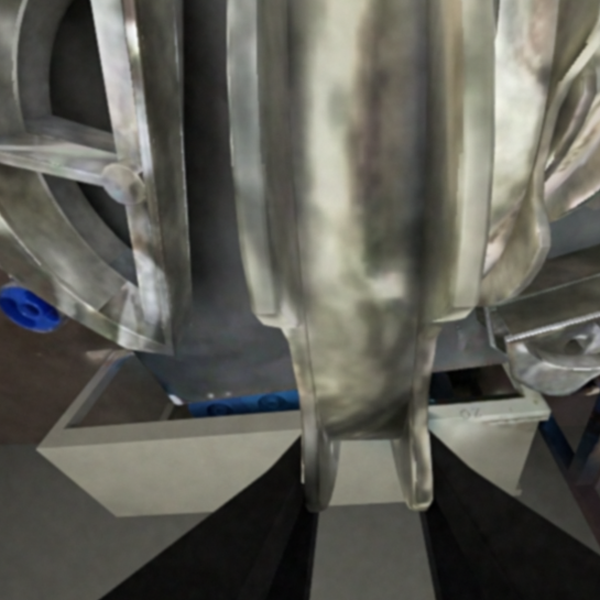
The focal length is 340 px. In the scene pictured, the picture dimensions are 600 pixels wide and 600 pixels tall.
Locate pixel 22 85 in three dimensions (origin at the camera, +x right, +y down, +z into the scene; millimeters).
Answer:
(-118, -94, 168)

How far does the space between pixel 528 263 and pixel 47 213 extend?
0.690 feet

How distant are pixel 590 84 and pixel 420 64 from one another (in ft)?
0.229

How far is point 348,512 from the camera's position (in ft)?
4.963

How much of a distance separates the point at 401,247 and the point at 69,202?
8.10 inches

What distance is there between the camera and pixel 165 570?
50 millimetres

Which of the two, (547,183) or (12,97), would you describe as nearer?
(547,183)

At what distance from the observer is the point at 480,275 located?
3.8 cm

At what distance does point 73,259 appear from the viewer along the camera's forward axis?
0.186 meters

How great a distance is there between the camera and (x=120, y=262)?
0.217 meters

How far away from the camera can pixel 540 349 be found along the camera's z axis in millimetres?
178

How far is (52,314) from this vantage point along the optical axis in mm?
786

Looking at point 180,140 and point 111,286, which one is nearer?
point 180,140

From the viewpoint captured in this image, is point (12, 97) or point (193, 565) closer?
point (193, 565)

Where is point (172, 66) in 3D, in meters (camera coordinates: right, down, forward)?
(-0.046, -0.088, 0.138)

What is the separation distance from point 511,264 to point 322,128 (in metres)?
0.101

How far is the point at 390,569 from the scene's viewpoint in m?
1.304
